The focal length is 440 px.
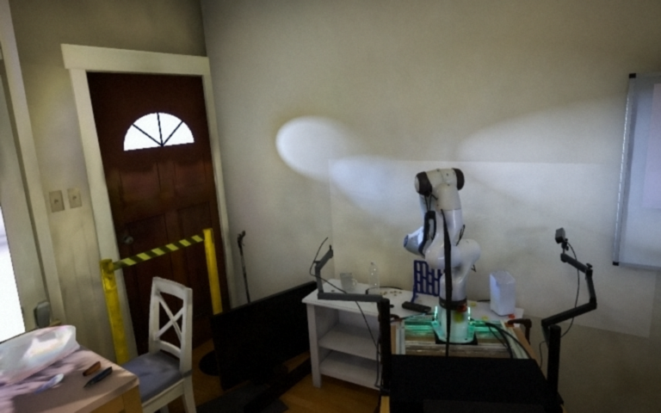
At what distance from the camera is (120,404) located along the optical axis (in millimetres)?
1711

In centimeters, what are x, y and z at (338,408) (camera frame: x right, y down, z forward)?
(4.9, 120.8, 260.8)

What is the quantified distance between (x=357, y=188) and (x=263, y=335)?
1139 mm

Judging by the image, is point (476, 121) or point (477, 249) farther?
point (476, 121)

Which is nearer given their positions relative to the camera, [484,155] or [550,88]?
[550,88]

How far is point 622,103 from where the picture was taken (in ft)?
6.490

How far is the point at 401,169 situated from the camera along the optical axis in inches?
103.37

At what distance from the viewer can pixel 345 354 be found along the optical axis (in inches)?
114.84

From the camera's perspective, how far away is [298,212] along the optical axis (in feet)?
10.250

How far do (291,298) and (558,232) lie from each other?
1688 millimetres

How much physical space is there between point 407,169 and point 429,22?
812 mm

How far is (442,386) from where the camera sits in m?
1.503

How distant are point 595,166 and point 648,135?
24.3 cm

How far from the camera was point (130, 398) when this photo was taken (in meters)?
1.738

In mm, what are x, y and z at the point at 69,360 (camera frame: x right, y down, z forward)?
(-1137, 672, 1897)

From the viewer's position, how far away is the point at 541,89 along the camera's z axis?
213.8cm

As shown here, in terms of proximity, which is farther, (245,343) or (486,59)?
(245,343)
